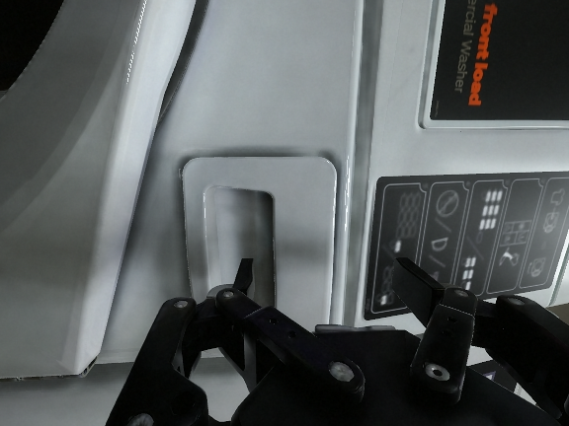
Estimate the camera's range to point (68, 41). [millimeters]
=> 102
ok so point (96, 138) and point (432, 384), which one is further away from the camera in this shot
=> point (96, 138)
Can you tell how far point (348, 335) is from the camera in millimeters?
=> 92
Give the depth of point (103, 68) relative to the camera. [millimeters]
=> 104
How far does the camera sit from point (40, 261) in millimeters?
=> 123
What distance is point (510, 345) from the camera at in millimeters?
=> 108
